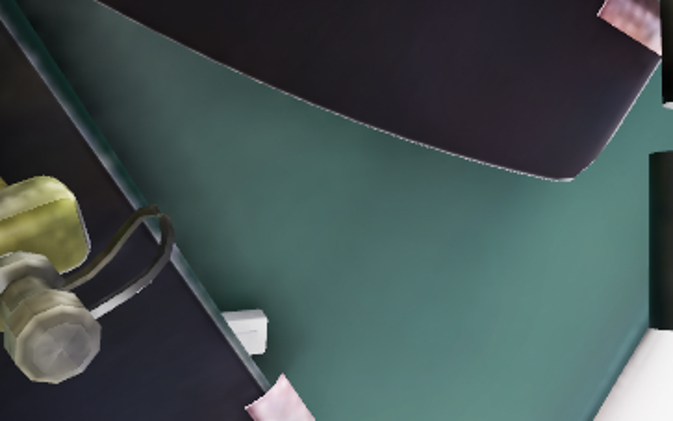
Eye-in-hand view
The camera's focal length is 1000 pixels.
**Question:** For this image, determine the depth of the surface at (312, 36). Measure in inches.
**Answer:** approximately 9.0 in

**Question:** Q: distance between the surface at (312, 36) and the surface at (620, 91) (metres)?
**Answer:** approximately 0.102 m

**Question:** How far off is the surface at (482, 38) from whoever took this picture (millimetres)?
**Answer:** approximately 252 mm

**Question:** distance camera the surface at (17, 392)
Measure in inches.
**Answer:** approximately 9.5 in

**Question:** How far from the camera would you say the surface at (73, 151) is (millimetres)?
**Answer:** approximately 211 mm

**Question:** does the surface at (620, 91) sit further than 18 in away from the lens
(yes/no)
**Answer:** no

